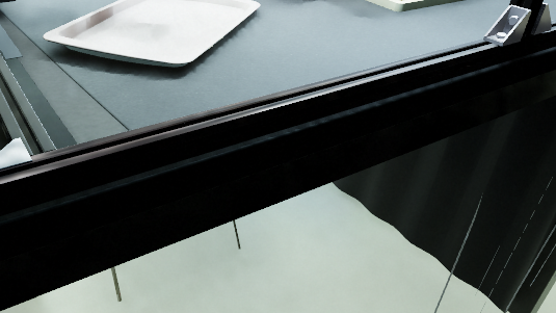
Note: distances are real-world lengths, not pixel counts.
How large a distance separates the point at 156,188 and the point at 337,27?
1.077 feet

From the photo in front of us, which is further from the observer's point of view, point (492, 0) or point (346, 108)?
point (492, 0)

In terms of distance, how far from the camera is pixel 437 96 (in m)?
0.432

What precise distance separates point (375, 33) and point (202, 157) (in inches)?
11.87

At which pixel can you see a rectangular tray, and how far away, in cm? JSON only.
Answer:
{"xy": [156, 31], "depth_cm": 48.5}

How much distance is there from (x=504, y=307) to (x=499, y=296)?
1.01 inches

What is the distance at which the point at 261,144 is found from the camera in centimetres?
32.8

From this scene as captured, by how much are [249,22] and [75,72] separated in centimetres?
21.3

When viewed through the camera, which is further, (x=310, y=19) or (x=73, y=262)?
(x=310, y=19)

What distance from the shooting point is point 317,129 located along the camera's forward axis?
1.170 feet

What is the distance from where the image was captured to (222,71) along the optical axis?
0.421 metres

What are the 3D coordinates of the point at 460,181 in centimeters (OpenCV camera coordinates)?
(43.4, 6.3, 120.4)

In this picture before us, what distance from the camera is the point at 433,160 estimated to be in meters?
1.241

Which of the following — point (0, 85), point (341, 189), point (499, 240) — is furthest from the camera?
point (341, 189)

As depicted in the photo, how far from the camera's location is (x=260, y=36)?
0.502m

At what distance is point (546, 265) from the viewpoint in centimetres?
111.1

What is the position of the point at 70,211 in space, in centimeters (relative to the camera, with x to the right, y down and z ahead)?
(-11.7, 3.1, 26.0)

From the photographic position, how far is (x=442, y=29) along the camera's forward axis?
557 mm
